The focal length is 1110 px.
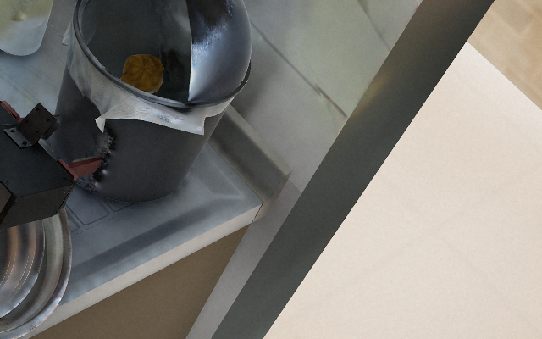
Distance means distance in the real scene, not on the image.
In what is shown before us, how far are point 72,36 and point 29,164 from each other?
6.22 inches

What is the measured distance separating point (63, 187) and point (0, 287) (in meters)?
0.116

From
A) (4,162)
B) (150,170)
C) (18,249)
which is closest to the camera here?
(4,162)

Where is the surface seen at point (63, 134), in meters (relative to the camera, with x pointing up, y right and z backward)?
(0.038, -0.225, -1.208)

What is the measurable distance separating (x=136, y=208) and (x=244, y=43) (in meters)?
0.234

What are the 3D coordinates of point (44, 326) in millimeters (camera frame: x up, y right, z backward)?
(-157, -226, -1115)

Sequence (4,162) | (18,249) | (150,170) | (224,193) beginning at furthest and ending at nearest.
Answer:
(224,193) → (150,170) → (18,249) → (4,162)

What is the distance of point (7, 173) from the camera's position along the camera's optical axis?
1.035 meters

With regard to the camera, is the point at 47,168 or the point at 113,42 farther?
the point at 113,42

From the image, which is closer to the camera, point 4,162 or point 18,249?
point 4,162

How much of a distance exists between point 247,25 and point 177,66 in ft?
0.520

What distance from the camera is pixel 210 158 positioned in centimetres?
132.4

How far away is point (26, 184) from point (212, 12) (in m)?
0.246

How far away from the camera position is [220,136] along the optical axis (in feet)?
4.393

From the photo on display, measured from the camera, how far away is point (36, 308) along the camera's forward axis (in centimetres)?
107.4

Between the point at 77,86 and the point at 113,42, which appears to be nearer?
the point at 77,86

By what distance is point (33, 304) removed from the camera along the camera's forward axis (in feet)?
3.557

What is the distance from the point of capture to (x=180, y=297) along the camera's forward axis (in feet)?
4.570

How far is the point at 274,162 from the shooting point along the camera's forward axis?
129.5 centimetres

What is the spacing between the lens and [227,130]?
132.8 cm

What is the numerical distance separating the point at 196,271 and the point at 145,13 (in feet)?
1.063

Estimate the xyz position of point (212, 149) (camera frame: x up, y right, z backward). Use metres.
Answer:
(0.024, -0.069, -1.335)

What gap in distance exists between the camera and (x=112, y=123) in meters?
1.144
